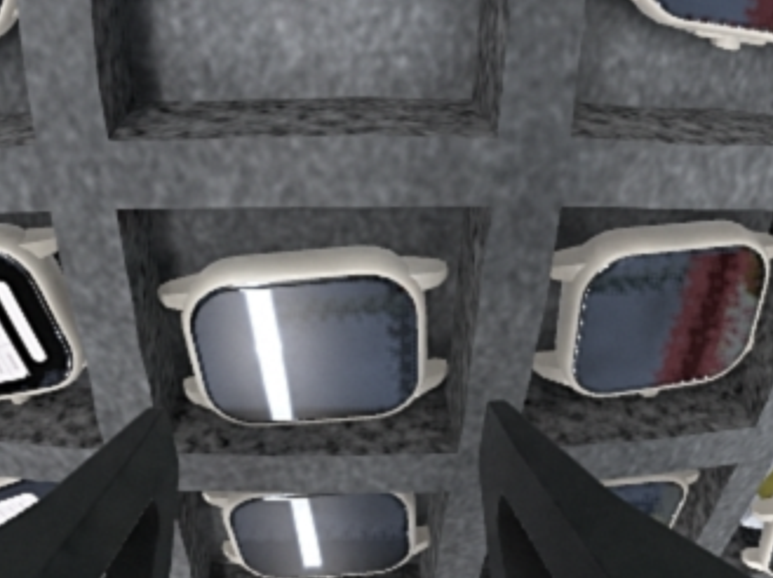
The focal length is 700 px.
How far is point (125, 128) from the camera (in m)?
0.110
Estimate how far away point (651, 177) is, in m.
0.107
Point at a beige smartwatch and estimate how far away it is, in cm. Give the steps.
Location: (297, 365)
Edges: (188, 344), (424, 328)
Size in the image = sqrt((424 - 188)^2 + (344 - 328)^2) = 237 px
True size: about 4.6 cm
Distance from the camera = focal length * true size / size in the image = 700 * 4.6 / 237 = 13.6 cm
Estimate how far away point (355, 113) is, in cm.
11.4
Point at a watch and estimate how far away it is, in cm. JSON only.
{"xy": [8, 325], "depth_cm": 13.2}
